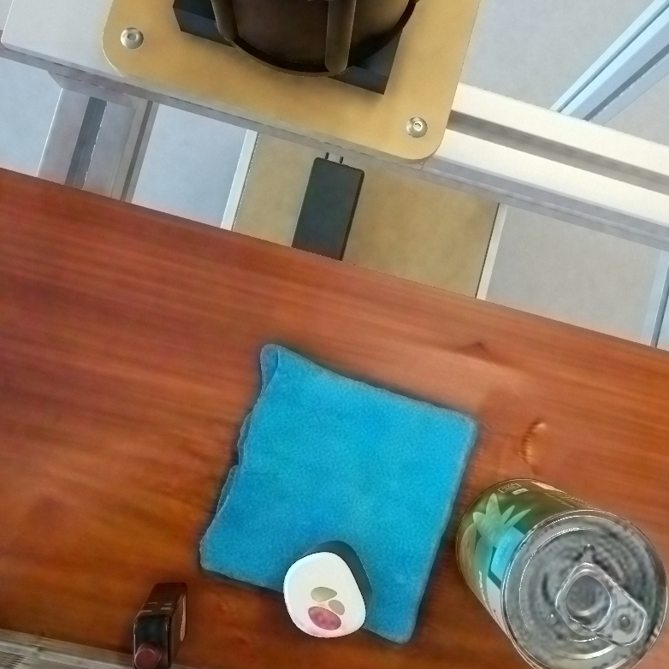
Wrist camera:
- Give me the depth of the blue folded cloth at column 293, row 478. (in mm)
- It's about 331mm away.
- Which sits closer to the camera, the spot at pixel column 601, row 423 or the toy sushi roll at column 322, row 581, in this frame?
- Closer: the toy sushi roll at column 322, row 581
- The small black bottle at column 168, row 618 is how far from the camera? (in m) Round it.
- Estimated at 0.29m.
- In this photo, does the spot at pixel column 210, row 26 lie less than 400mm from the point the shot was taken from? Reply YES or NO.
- YES
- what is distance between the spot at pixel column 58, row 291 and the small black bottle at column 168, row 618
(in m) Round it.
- approx 0.16m
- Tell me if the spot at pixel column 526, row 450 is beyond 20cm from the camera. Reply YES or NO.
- YES
